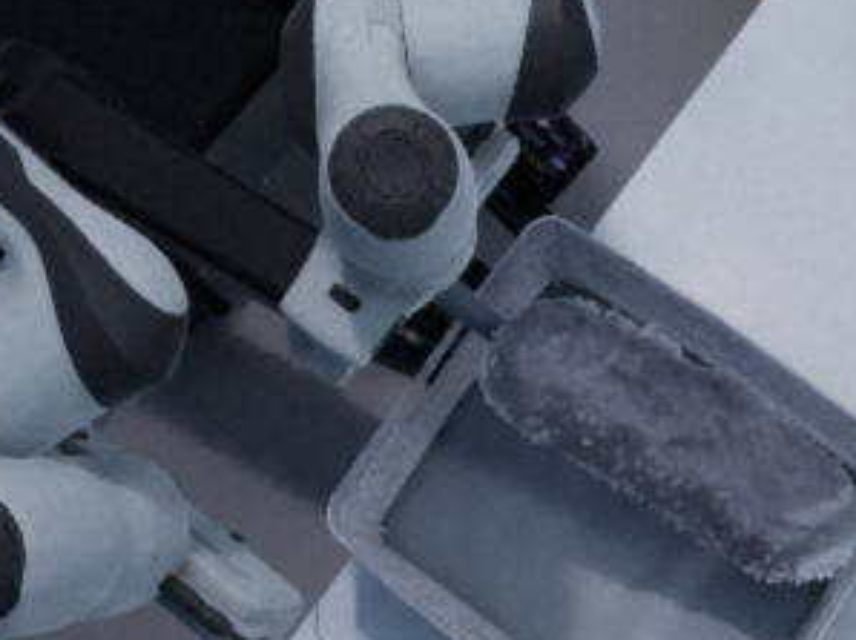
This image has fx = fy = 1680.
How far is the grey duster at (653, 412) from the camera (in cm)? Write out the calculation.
Real size ≈ 10.3 cm
Opposite edges: (609, 484), (687, 359)
Size in the image = √((687 − 609)² + (484 − 359)²) = 147 px
Distance from the camera = focal length × real size ÷ size in the image = 1680 × 10.3 ÷ 147 = 117.7 cm
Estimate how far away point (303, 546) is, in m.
2.038
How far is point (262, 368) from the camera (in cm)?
211.5
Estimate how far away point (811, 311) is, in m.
1.351
